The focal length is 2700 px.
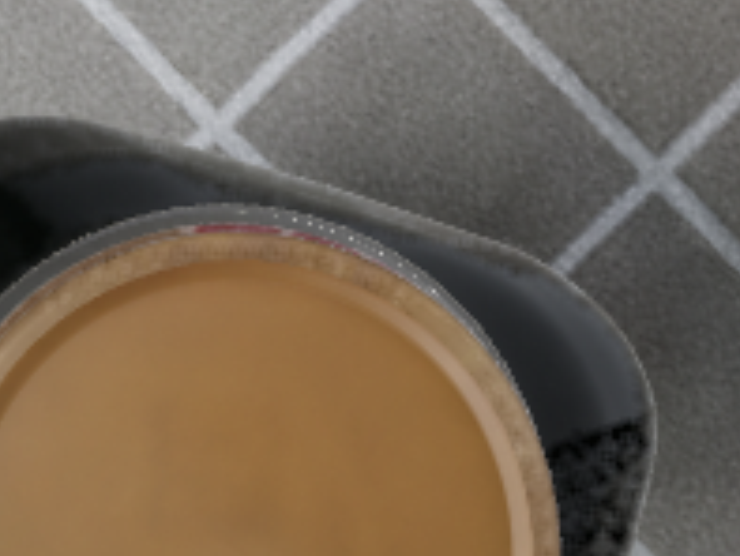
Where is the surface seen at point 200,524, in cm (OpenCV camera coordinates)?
(-0.8, 1.2, 13.3)

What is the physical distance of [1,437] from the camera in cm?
13.3

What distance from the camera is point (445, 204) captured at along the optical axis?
14.94 inches

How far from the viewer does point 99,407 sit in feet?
0.437

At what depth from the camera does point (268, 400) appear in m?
0.134

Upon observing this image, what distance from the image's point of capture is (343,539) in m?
0.134

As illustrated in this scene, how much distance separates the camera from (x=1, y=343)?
133mm

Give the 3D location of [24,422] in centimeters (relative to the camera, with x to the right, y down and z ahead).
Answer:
(-1.7, 0.7, 13.3)

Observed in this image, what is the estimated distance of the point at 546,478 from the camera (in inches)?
5.29

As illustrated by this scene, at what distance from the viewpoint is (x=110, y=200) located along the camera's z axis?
0.182m

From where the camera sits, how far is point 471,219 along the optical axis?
38.0cm

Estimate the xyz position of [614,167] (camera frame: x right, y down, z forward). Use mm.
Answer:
(34, -15, 382)
